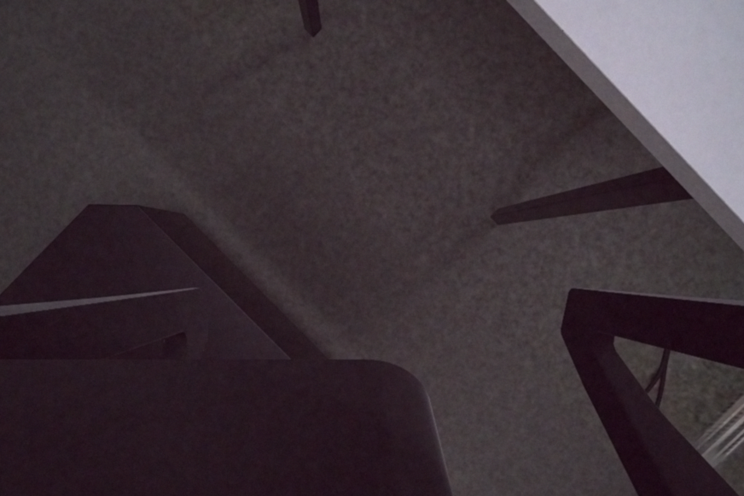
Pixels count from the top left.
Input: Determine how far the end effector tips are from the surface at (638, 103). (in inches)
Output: 11.3 in from the fingertips.
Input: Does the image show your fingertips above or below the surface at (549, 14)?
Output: The fingertips appear below the surface at (549, 14) in the image.
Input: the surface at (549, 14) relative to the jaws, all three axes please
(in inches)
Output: Shift 4.9 in to the right, 4.1 in up and 9.1 in forward.
